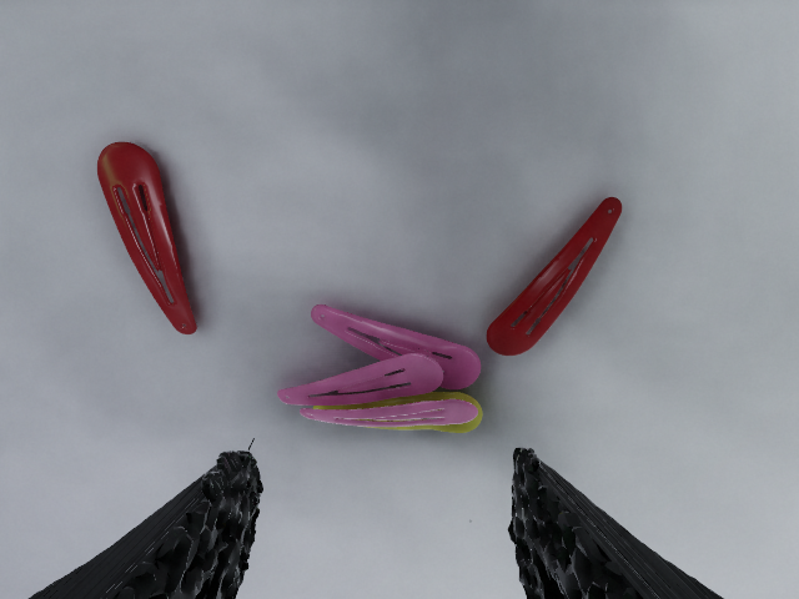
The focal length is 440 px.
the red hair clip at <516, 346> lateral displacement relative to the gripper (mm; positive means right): 33
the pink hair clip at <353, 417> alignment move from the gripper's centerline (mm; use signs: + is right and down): [-8, -2]
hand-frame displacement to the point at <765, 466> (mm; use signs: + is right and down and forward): [114, 27, 27]
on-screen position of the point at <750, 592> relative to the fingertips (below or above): below
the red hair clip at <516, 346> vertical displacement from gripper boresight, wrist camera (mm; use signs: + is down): -17
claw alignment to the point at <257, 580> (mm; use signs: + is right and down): [-45, 77]
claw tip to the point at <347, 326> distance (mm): 34
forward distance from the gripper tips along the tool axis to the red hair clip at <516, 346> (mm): 24
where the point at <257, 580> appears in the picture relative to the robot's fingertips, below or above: below
